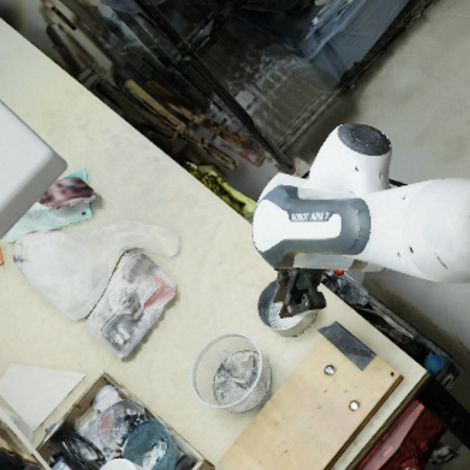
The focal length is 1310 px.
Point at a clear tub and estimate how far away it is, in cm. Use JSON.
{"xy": [232, 377], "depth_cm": 193.2}
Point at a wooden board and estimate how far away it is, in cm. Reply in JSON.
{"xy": [336, 370], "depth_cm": 188.2}
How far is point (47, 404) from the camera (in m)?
2.046
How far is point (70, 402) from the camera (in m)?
2.039
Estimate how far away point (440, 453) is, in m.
2.029
